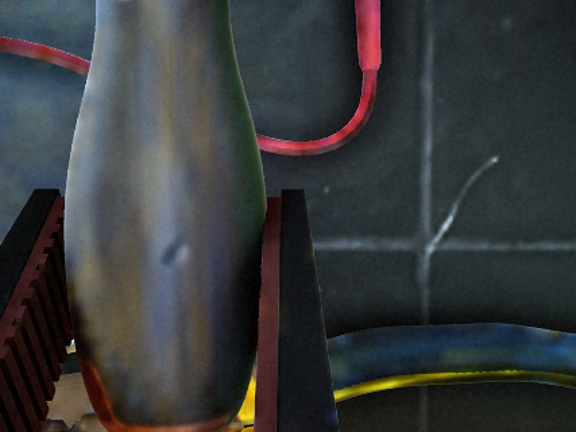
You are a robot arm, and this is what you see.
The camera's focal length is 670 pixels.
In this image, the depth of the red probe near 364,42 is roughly 19.2 centimeters.
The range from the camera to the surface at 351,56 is 19.9 centimeters.
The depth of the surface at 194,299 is 11.2 centimeters.
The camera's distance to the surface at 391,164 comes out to 20.2 centimeters.
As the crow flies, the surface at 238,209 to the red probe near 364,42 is 9.6 centimeters.
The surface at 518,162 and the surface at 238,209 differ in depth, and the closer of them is the surface at 238,209.
